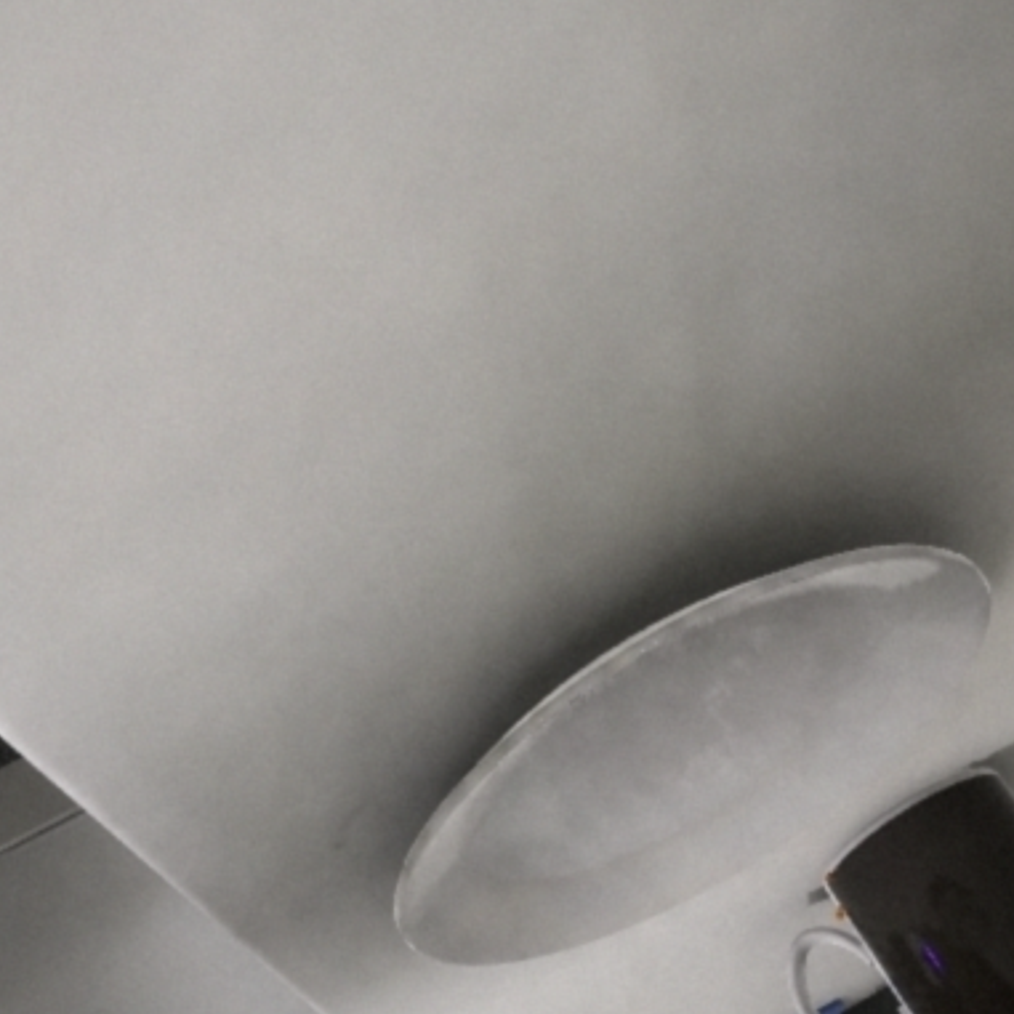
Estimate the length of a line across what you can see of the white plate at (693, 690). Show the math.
True size ≈ 18.4 cm
Edge pixels: (399, 926), (984, 575)
Size in the image = √((984 - 399)² + (926 - 575)²) = 682 px
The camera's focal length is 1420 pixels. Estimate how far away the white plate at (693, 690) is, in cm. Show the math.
Distance from the camera = focal length × true size / size in the image = 1420 × 18.4 / 682 = 38.3 cm
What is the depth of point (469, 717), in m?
0.351
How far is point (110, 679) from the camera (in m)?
0.273
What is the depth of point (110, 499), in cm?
23.5
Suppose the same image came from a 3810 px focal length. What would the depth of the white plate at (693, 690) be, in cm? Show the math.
Distance from the camera = focal length × true size / size in the image = 3810 × 18.4 / 682 = 102.8 cm
